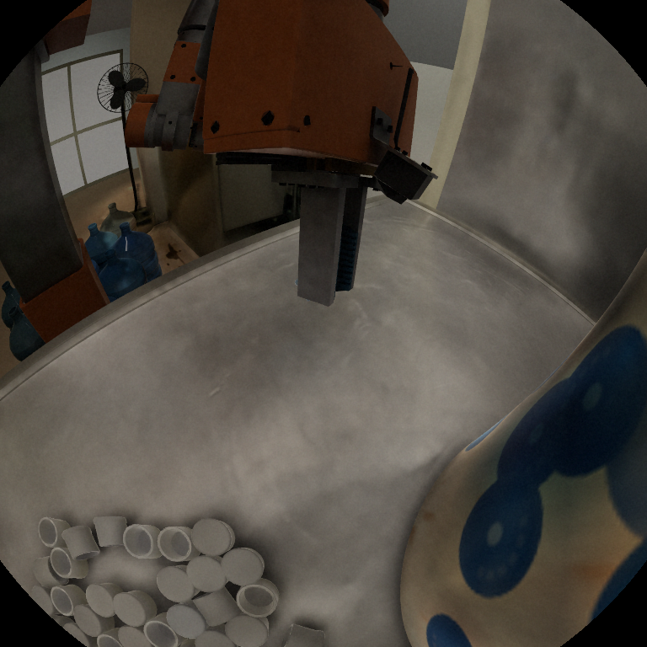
[request] Quick one: depth of the surface at (x=182, y=477)?
A. 130.8 centimetres
B. 60.6 centimetres
C. 13.0 centimetres
D. 28.1 centimetres
[reply] C.
[request] what's the real distance the small hollow cylinder at (x=87, y=529) to the small pale cylinder at (x=189, y=604)
A. 11.6 centimetres
B. 7.2 centimetres
C. 4.5 centimetres
[reply] B.
[request] Along the viewing direction, how far away is the small pale cylinder at (x=189, y=604)?
A. 2.4 centimetres
B. 4.2 centimetres
C. 7.3 centimetres
[reply] C.
[request] In three-dimensional space, how far apart are the surface at (x=483, y=65) and the surface at (x=585, y=225)?
A. 18.5 centimetres
B. 11.9 centimetres
C. 7.7 centimetres
D. 28.9 centimetres
[reply] D.
[request] Is the surface at (x=585, y=225) in front of the surface at (x=403, y=441), as seen from the camera?
A. Yes
B. No
[reply] B.
[request] Of the small hollow cylinder at (x=87, y=529) and the surface at (x=483, y=65), which has the smaller depth?
A. the small hollow cylinder at (x=87, y=529)
B. the surface at (x=483, y=65)
[reply] A.
